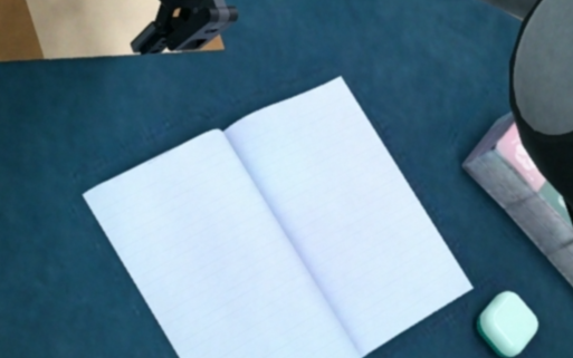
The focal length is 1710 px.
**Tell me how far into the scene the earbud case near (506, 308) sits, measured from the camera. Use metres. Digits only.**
1.39

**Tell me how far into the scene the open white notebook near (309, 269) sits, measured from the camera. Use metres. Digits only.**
1.32

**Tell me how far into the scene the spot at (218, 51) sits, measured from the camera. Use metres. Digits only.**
1.37

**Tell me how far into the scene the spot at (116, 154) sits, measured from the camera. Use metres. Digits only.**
1.27

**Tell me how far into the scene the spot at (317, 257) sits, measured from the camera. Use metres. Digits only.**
1.33

